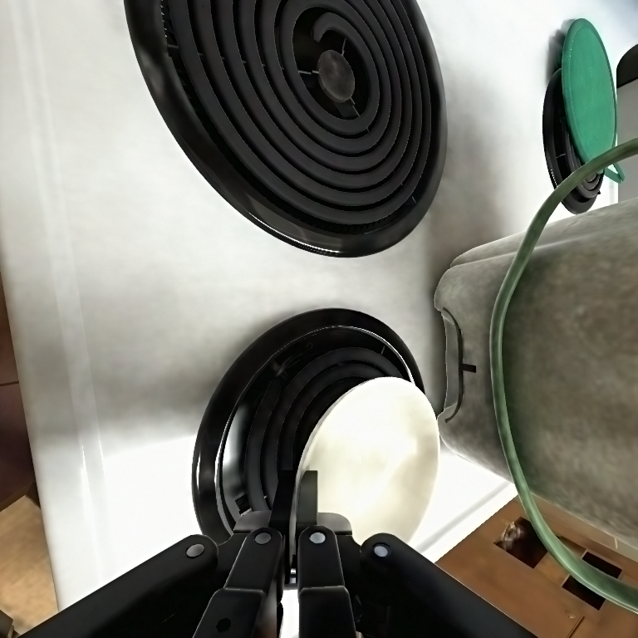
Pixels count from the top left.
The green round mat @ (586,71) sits 396 mm from the camera.
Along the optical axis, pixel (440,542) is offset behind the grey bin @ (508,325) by 60 mm.
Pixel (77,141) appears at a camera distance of 141 mm.
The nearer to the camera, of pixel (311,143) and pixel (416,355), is pixel (311,143).
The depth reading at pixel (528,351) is 209 mm.
